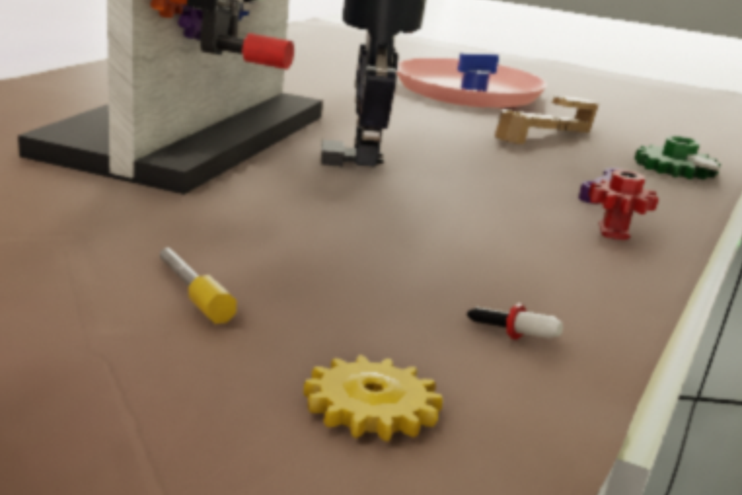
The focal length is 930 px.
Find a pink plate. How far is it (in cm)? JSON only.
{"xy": [441, 73], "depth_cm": 129.7}
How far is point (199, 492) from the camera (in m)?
0.44
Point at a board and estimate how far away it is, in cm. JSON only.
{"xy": [244, 110], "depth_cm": 97.7}
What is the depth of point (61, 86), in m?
1.08
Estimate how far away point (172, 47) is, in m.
0.81
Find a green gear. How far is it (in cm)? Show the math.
Position in the image: (678, 162)
Edge pixels: (634, 157), (716, 157)
Apparent span = 716 − 634 = 82 px
True span ≈ 8.9 cm
Distance from the camera = focal length × true span / apparent span = 930 × 8.9 / 82 = 100.9 cm
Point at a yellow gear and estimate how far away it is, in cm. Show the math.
Position in the image: (382, 400)
Edge pixels: (303, 389), (441, 407)
Apparent span = √((441 − 303)² + (407 − 389)²) = 139 px
True span ≈ 7.7 cm
Distance from the camera = focal length × true span / apparent span = 930 × 7.7 / 139 = 51.5 cm
